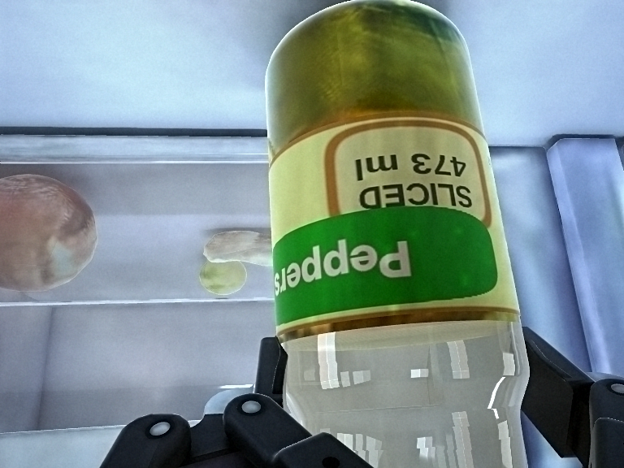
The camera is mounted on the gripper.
- For the spot at x=523, y=18 and the spot at x=414, y=163, how much farther from the camera is the first?
- 56 mm farther.
- For the spot at x=592, y=79 and the spot at x=351, y=297, how much farther from the camera is the first?
- 102 mm farther.
- For the spot at x=448, y=36 and the spot at x=338, y=289, how much farther from the camera is the first?
- 26 mm farther.
